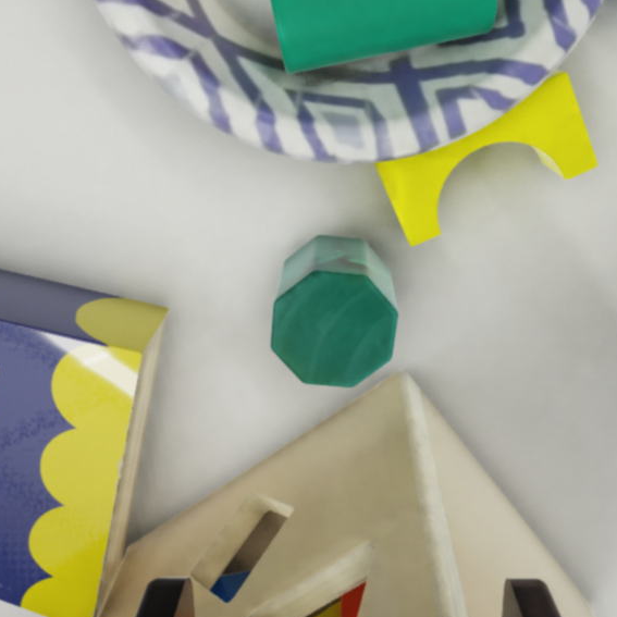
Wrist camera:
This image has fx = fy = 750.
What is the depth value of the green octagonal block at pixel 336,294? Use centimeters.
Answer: 22.4 cm
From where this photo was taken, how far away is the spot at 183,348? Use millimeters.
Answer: 279 mm
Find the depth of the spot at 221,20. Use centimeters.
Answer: 22.6 cm
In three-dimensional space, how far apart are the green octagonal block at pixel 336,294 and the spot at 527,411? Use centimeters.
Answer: 10.5 cm
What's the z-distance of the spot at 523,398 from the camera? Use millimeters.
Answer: 281 mm
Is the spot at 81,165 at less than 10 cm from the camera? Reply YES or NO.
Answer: NO
